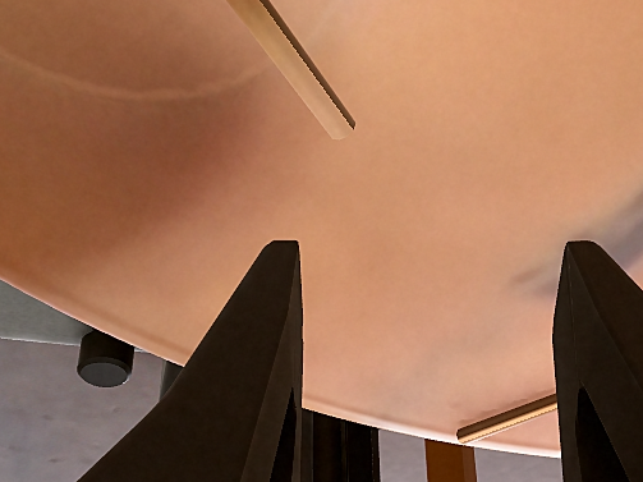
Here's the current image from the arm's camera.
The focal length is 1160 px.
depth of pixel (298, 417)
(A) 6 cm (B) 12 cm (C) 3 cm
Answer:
(B)
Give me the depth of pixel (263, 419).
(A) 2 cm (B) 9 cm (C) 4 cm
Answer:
(B)
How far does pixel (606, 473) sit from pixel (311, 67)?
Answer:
6 cm.
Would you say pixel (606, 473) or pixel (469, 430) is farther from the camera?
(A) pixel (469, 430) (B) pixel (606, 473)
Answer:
(A)
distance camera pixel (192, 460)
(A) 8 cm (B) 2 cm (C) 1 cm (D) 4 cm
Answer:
(A)
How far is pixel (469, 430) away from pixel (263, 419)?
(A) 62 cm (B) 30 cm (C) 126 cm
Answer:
(B)
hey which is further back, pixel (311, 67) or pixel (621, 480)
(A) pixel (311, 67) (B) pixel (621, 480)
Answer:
(A)
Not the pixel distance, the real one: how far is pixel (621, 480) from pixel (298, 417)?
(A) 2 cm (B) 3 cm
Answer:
(B)
